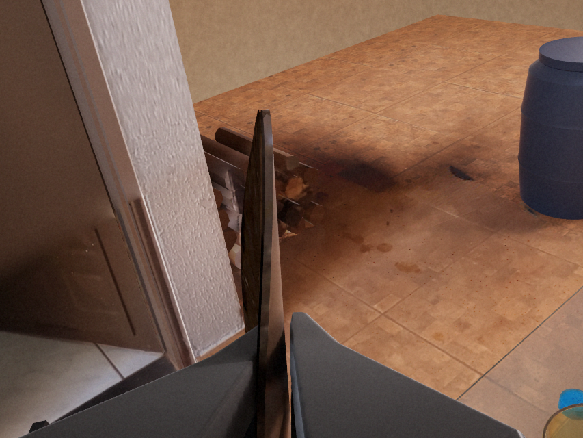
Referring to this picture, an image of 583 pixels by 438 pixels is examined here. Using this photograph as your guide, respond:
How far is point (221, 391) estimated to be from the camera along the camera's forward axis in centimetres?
7.0

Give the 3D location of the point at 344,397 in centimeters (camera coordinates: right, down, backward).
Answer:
(0.5, 1.8, -5.8)

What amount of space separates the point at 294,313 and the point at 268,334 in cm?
3.0

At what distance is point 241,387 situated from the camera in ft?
0.257

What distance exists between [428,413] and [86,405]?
1.802 metres

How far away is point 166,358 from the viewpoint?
1.791 m

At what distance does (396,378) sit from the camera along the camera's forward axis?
66mm

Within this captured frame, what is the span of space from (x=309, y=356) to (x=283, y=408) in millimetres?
34

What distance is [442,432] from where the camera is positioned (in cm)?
4.8

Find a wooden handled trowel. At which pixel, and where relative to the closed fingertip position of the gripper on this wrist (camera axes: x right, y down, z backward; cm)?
[255, 268], offset (-0.6, -1.7, 0.0)

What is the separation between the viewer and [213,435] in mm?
61

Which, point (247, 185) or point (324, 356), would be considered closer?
point (324, 356)

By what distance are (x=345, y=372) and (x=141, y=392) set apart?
25 mm

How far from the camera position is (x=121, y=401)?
6.7 cm

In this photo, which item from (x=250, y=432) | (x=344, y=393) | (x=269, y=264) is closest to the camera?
(x=344, y=393)

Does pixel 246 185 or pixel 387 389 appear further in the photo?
pixel 246 185

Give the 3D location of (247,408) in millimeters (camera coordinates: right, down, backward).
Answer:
(-6, 28, -83)

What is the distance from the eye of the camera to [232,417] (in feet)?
0.237
